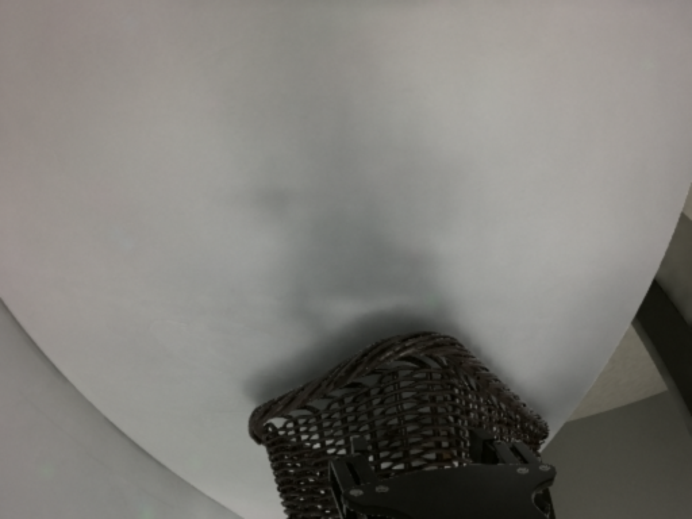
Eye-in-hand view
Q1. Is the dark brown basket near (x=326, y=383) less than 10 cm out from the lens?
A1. no

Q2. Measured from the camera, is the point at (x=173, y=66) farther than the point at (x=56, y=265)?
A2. no

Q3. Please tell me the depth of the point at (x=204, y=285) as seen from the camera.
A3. approximately 21.7 cm

